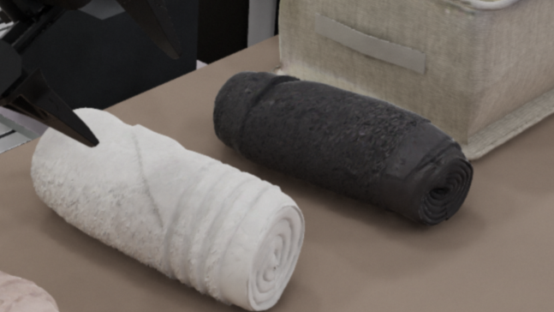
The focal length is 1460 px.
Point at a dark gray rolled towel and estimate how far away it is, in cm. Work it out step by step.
Position in the image: (277, 120)
Endpoints: (216, 96), (470, 186)
Apparent size = √((470 − 216)² + (186 − 96)²) = 269 px
Real size ≈ 21.2 cm
Distance from the camera = focal length × real size / apparent size = 1460 × 21.2 / 269 = 115.1 cm
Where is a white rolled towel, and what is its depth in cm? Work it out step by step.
Position in the image: (200, 226)
Endpoints: (36, 148), (295, 265)
Apparent size = √((295 − 36)² + (265 − 148)²) = 284 px
Real size ≈ 21.1 cm
Distance from the camera = focal length × real size / apparent size = 1460 × 21.1 / 284 = 108.5 cm
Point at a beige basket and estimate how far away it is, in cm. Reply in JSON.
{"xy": [525, 11], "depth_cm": 117.7}
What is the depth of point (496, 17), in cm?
114.8
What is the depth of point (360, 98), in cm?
114.2
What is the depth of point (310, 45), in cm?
129.1
